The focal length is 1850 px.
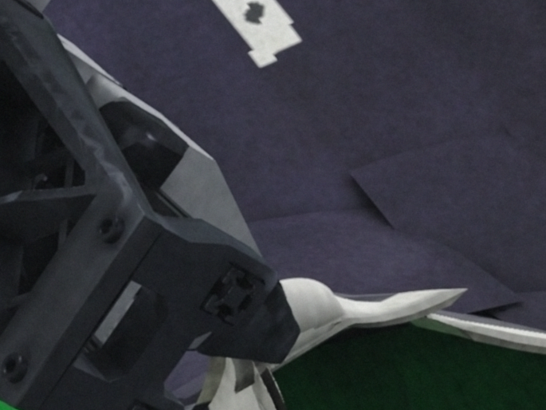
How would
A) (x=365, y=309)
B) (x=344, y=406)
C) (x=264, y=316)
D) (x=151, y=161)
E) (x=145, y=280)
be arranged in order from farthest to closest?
(x=344, y=406), (x=365, y=309), (x=264, y=316), (x=151, y=161), (x=145, y=280)

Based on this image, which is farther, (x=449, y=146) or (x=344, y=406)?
(x=449, y=146)

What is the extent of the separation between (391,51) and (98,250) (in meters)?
0.371

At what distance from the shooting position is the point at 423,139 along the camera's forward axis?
25.57 inches

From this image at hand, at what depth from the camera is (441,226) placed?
2.021ft

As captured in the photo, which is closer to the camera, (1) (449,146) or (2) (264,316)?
(2) (264,316)

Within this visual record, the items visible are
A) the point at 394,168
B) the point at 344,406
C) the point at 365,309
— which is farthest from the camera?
the point at 394,168

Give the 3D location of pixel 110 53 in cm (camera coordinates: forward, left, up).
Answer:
(67.7, 5.9, 5.6)

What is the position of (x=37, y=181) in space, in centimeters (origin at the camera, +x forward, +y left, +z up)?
(40.2, 5.1, 0.5)

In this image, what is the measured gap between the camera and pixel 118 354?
0.329 meters

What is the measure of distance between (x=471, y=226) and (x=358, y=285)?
57 mm

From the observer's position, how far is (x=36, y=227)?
332 mm

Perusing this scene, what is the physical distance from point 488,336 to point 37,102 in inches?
7.45

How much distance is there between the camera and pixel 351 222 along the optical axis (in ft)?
2.043

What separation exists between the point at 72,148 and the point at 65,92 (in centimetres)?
1.2

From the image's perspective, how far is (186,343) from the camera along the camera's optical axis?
0.330 metres

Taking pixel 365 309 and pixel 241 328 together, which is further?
pixel 365 309

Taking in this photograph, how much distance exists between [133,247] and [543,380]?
0.313 metres

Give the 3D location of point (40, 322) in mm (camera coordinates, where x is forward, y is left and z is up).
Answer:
(318, 40, -20)

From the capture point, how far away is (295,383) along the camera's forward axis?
603mm

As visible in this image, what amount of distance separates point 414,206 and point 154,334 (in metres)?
0.307

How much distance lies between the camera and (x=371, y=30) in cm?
68.0

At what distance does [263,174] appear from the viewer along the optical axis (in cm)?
64.1
